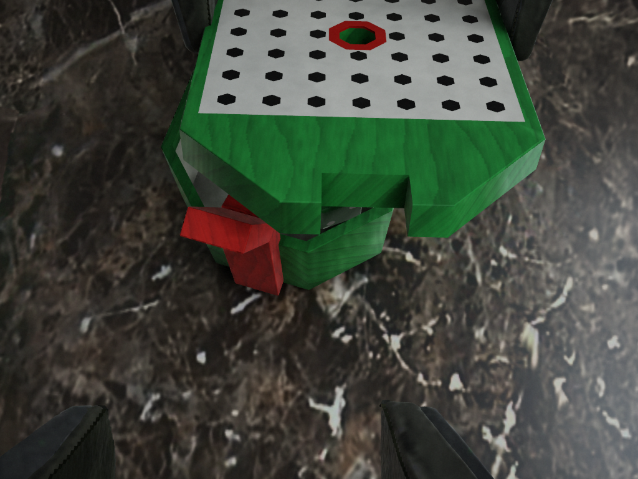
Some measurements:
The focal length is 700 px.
In this photo, does point column 162, row 468 lie less than 9 centimetres from the point the shot was taken from? Write 1 for yes and 0 for no. 0
distance from camera to point column 493, row 61 (centimeters)? Say it as you would aloud. Fifteen centimetres
is point column 256, row 121 further away than 20 centimetres from cam
Write 1 for yes and 0 for no. 0
When you look at this picture and think about how far things are from the camera, which would you say is nearer, point column 207, row 49 or point column 320, row 176? Point column 320, row 176
Need depth of point column 188, row 309 from the camera. Give it in centimeters. Say it as you would aloud. Twenty-one centimetres
